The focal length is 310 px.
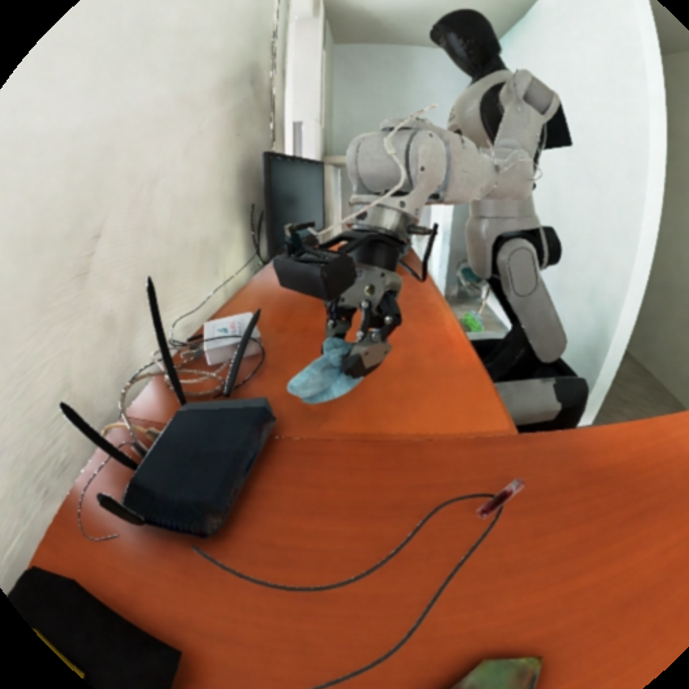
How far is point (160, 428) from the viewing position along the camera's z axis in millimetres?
328

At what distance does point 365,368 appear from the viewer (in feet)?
1.116

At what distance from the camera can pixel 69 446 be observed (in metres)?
0.255

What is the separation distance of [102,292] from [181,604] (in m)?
0.376

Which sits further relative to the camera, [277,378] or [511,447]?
[277,378]

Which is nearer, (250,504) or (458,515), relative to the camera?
(458,515)

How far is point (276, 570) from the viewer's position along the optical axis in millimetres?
191

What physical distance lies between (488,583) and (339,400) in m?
0.265

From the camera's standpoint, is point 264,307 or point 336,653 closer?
point 336,653

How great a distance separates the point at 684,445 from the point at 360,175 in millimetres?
571

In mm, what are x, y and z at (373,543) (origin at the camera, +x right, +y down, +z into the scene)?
(20, 162, 213)

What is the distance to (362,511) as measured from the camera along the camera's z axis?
0.240 m

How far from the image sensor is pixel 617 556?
14.5 cm

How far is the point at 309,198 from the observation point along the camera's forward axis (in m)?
0.942

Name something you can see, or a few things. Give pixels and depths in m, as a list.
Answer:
- black router (232, 432): 0.293 m
- light blue cloth (310, 381): 0.304 m

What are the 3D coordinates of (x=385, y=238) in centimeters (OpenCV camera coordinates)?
(3.9, -10.4, 28.6)

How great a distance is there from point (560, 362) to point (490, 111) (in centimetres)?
112.4

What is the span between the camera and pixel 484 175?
36.1 centimetres
